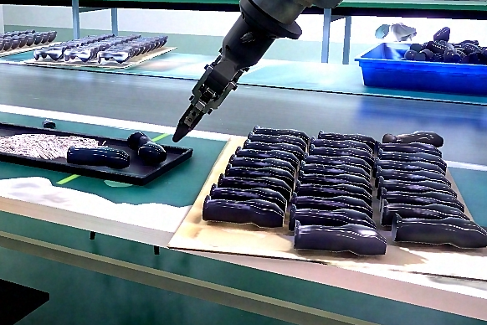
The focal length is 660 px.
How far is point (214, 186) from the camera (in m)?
0.775
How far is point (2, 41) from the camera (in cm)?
207.9
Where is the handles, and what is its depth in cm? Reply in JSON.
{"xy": [118, 51], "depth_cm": 184.6}
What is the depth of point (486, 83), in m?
1.407
